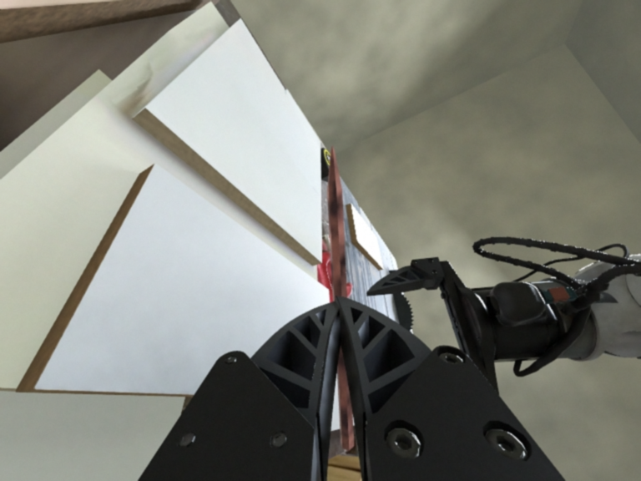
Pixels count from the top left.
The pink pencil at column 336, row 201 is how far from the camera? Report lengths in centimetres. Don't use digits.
eleven centimetres
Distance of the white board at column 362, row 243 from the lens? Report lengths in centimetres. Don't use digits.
sixty-eight centimetres
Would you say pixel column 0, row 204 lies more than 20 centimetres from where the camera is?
no
